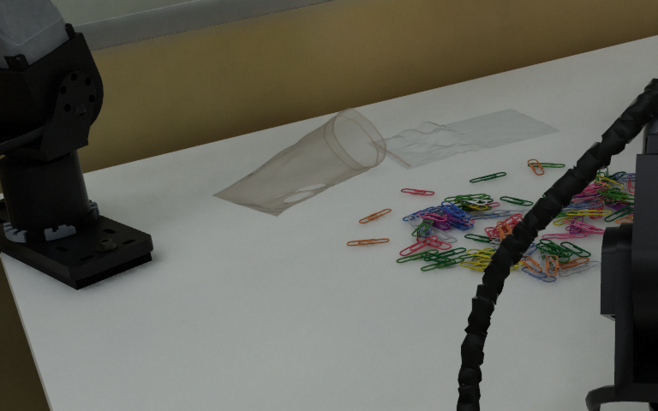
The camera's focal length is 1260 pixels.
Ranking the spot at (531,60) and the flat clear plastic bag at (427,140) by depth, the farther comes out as the spot at (531,60).
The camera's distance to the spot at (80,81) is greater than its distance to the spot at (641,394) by 458 mm.
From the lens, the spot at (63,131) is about 929 mm away.
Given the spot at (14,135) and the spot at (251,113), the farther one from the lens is the spot at (251,113).
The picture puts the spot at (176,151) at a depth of 1212 mm.
